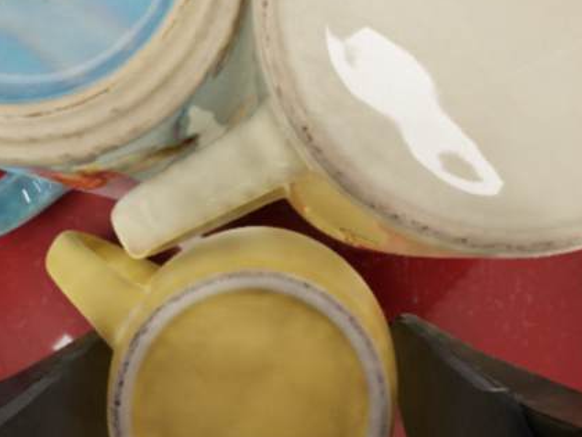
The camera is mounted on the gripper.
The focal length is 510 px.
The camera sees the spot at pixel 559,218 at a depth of 10 cm.
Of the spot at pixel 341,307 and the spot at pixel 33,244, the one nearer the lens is the spot at pixel 341,307.
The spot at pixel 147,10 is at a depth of 9 cm.
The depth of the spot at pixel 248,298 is 10 cm.
